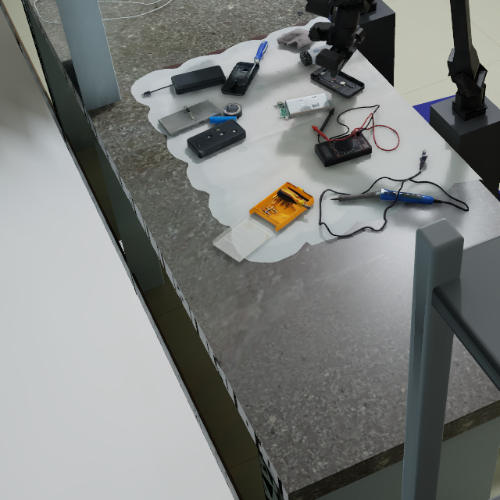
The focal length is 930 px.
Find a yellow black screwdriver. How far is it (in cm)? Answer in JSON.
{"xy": [283, 194], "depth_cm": 214.1}
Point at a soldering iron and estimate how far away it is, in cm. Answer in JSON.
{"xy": [391, 196], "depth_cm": 212.1}
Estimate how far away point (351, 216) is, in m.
2.115
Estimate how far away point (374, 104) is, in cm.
239.2
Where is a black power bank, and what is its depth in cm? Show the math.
Location: (202, 77)
Edges: (144, 92), (224, 73)
Apparent size = sqrt((224 - 144)**2 + (92 - 73)**2) = 82 px
Physical size ~ 22.1 cm
Distance from the camera = focal length * physical size / apparent size = 930 * 22.1 / 82 = 250.6 cm
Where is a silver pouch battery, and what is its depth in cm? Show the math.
Location: (290, 108)
Edges: (278, 110), (328, 101)
Apparent size = sqrt((328 - 278)**2 + (110 - 101)**2) = 51 px
Physical size ~ 13.1 cm
Distance from the camera = focal length * physical size / apparent size = 930 * 13.1 / 51 = 238.9 cm
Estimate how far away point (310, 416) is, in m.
1.755
